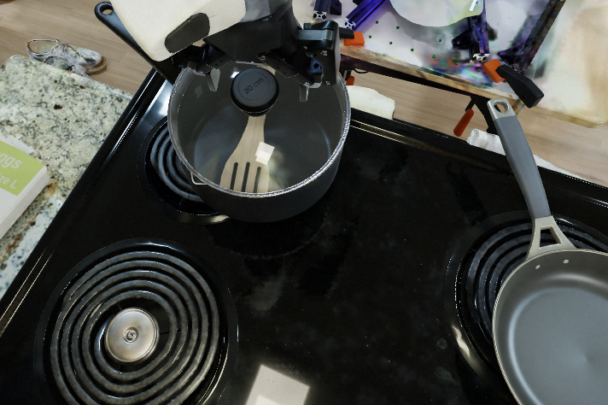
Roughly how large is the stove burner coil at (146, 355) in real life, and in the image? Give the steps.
Real span ≈ 18.5 cm
Endpoints: (83, 276), (183, 401)
Span in pixels = √((183 - 83)² + (401 - 276)²) = 160 px
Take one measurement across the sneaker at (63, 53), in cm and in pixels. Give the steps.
Real span ≈ 31.8 cm
Endpoints: (26, 45), (105, 64)
Span in pixels = √((105 - 26)² + (64 - 45)²) = 81 px
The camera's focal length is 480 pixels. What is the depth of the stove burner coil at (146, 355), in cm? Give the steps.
Distance from the camera = focal length · real span / span in pixels = 480 · 18.5 / 160 = 55.5 cm
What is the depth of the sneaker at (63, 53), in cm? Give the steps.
Distance from the camera = focal length · real span / span in pixels = 480 · 31.8 / 81 = 188.4 cm
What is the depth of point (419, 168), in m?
0.63
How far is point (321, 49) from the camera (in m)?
0.38
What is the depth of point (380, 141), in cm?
65.2
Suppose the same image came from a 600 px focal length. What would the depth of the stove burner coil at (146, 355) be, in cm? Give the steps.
Distance from the camera = focal length · real span / span in pixels = 600 · 18.5 / 160 = 69.4 cm
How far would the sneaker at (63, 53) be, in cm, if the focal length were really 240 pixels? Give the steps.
Distance from the camera = focal length · real span / span in pixels = 240 · 31.8 / 81 = 94.2 cm
